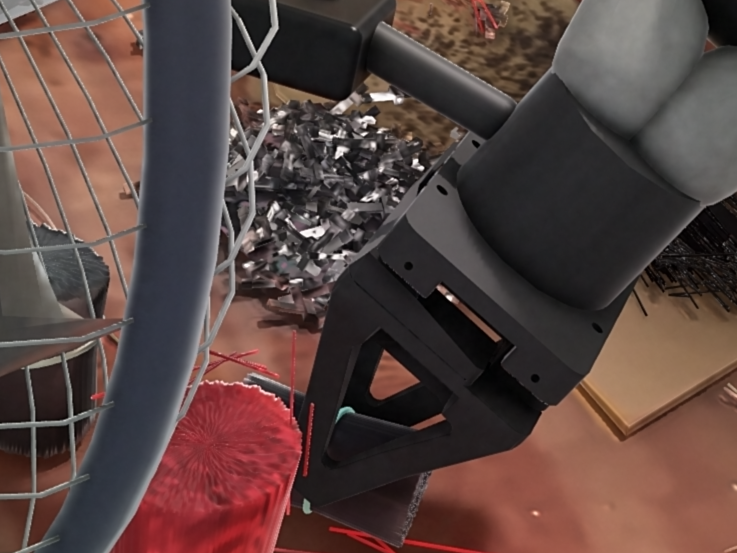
**Question:** Guess how far the spot at pixel (43, 420) is from the lens. Measure in mm.
**Answer:** 789 millimetres

**Question:** Give me the range from the camera to the spot at pixel (134, 542). Measure in mm.
**Answer:** 672 millimetres

**Question:** camera to the spot at pixel (554, 391) distance pls
Measure in mm.
**Answer:** 708 millimetres

**Question:** Estimate the distance that separates the spot at pixel (554, 391) and the spot at pixel (134, 542). Measure in mm.
**Answer:** 120 millimetres

